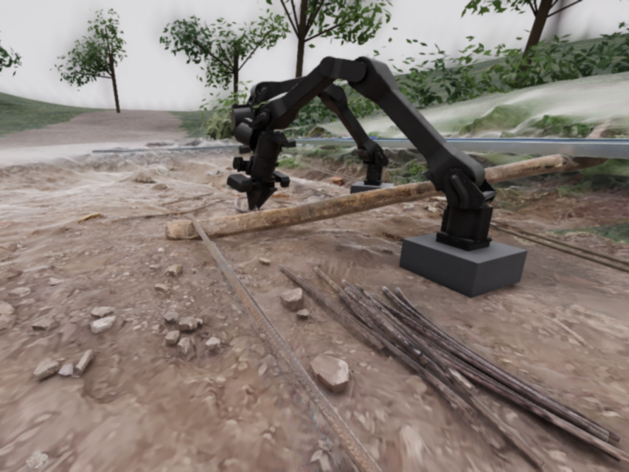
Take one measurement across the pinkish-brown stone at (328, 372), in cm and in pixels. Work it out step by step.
True size ≈ 3.3 cm
Endpoints: (320, 382), (341, 360)
Size in pixels = √((341 − 320)² + (382 − 360)²) = 30 px
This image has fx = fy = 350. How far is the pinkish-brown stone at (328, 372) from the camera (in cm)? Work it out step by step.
Distance from the camera = focal length × true size / size in pixels = 350 × 3.3 / 30 = 38.5 cm
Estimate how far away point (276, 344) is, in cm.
33.7
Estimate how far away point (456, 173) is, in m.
0.56
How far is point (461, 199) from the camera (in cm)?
55.4
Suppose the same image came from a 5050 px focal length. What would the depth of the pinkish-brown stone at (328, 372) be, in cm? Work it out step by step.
Distance from the camera = focal length × true size / size in pixels = 5050 × 3.3 / 30 = 555.5 cm
